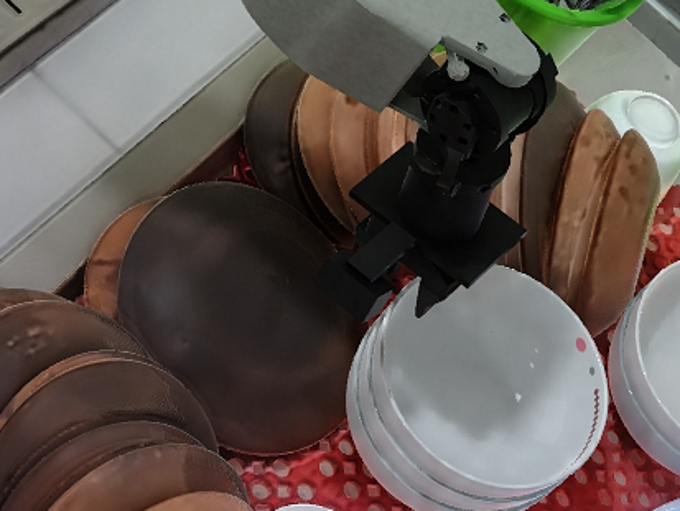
1. Distance of the point at (203, 386) from the lens?
1.43 meters.
2. What's the 3D distance the point at (203, 386) to the point at (328, 164)?
0.21 meters.
3. From the camera's point of view, how much farther is the point at (338, 391) than the point at (461, 94)?
0.24 meters.
4. How far does the camera sit from the point at (493, 145)?
1.25 meters.
